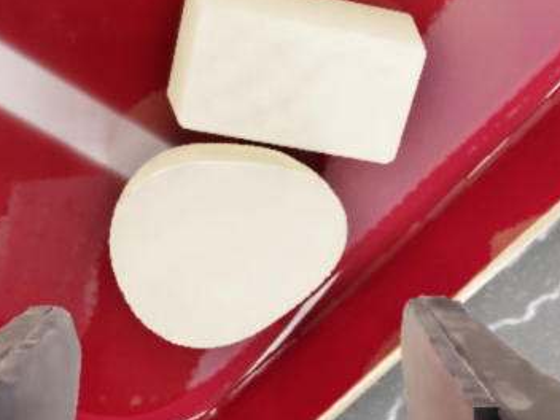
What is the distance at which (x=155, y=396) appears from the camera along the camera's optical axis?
198 mm

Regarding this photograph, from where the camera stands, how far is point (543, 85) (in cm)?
18.0

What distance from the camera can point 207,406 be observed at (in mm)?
200

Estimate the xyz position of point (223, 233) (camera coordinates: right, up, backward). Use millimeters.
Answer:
(-9, -4, -168)

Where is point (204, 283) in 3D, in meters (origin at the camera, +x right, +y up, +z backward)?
(-0.012, -0.012, -0.171)

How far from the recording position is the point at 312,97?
0.528ft

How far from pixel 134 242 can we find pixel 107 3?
0.117ft

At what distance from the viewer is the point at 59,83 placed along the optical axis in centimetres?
17.0

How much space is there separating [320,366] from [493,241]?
37 mm

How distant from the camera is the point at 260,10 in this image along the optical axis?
6.14 inches

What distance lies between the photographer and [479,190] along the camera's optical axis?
0.599 ft

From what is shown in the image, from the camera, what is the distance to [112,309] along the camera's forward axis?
0.19m
